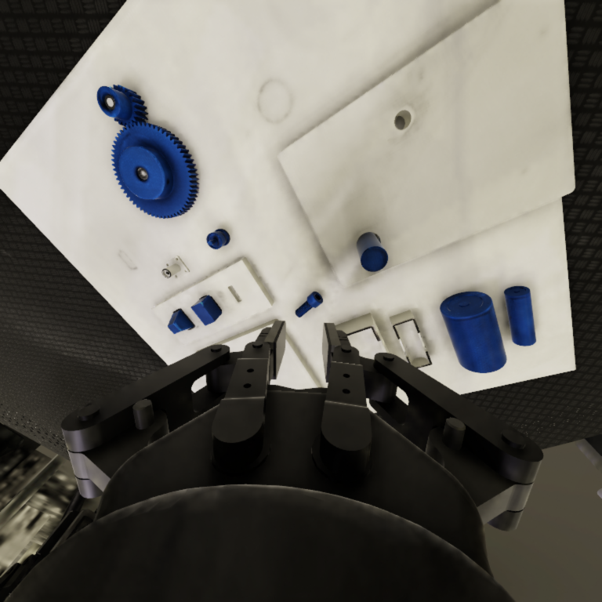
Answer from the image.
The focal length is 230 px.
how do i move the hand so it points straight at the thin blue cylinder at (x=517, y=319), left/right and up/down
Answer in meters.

right by 0.165 and up by 0.003

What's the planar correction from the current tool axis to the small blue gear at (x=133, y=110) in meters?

left by 0.114 and up by 0.146

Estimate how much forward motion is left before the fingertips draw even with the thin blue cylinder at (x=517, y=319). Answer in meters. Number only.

0.039

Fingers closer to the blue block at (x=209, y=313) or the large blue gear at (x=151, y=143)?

blue block

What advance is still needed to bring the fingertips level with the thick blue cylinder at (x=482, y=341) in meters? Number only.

0.024

